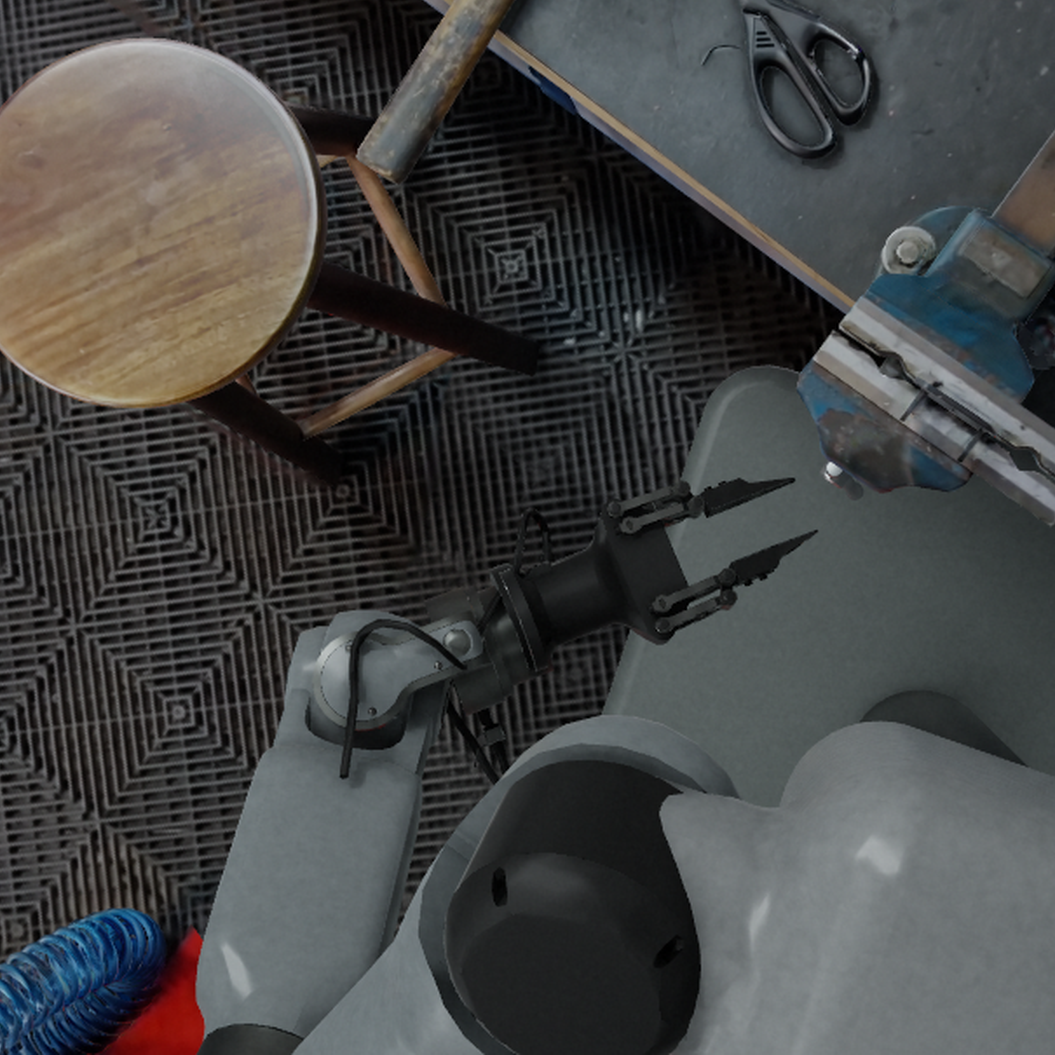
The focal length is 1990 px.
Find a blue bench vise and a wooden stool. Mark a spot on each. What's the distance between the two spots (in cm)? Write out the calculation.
Blue bench vise: at (966, 323), depth ≈ 106.3 cm
Wooden stool: at (183, 265), depth ≈ 142.1 cm
Offset across the image ≈ 48.3 cm
Depth offset = 142.1 − 106.3 = 35.8 cm
Distance = √(offset across the image² + depth offset²) = √(48.3² + 35.8²) = 60.1 cm
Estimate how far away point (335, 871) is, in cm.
108.0
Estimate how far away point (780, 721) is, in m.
1.796
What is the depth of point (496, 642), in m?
1.191
